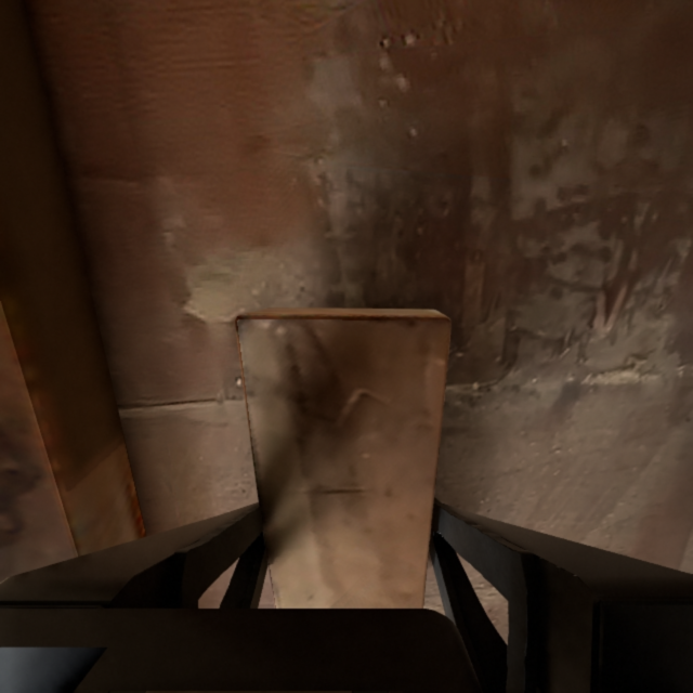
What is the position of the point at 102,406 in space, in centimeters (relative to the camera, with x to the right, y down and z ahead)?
(-10.0, 2.4, 11.4)

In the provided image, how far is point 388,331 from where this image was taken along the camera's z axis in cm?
7.5

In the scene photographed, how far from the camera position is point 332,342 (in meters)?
0.077

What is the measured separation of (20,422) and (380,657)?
4.83 inches

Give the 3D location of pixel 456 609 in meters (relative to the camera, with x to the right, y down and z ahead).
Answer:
(0.033, 0.079, 0.085)

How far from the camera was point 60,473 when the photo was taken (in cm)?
9.6

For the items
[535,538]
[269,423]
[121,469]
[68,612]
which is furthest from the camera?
[121,469]

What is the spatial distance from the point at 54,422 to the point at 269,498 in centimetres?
7.7

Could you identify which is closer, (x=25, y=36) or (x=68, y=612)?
(x=68, y=612)

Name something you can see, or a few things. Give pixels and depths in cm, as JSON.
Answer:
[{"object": "wooden block", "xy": [323, 396], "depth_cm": 8.2}]

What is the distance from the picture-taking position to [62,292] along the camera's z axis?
0.099 m

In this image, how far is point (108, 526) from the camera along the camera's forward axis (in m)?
0.116

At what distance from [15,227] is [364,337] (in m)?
0.111

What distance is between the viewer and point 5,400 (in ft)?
0.287

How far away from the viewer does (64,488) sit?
98 millimetres

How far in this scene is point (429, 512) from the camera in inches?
3.56

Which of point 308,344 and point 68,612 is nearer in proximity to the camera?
point 68,612

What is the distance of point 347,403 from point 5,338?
0.103m
